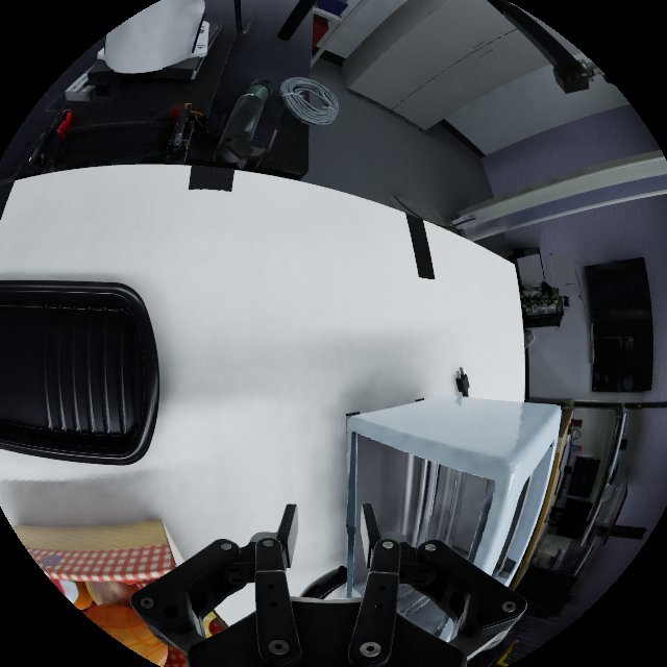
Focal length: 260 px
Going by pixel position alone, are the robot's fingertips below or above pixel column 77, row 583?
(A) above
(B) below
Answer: (A)
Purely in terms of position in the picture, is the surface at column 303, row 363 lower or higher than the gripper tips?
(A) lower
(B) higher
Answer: (B)
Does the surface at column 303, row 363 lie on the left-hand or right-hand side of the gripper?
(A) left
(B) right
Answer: (A)
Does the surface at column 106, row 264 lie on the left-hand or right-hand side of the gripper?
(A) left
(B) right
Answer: (A)
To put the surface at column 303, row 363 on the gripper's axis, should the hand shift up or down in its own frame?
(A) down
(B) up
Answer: (B)
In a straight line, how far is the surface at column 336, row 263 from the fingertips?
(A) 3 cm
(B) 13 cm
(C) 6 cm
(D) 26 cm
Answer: (D)
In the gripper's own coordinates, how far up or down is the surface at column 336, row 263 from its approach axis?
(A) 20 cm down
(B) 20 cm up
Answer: (B)
